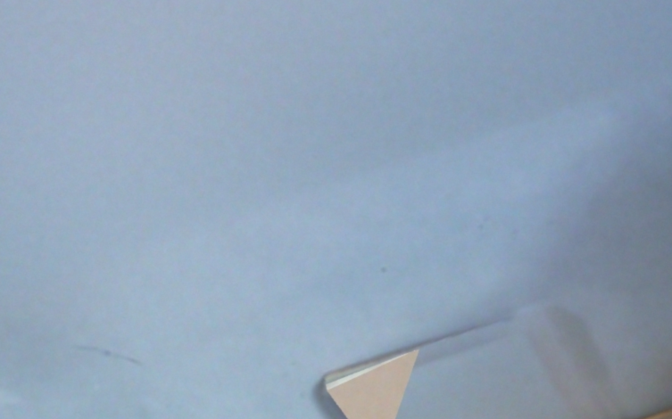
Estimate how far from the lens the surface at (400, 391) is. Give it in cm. 73.9 cm
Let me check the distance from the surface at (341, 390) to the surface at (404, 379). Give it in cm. 3.9 cm
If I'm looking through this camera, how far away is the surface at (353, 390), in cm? 73.4 cm
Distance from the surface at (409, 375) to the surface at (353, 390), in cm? 3.5 cm
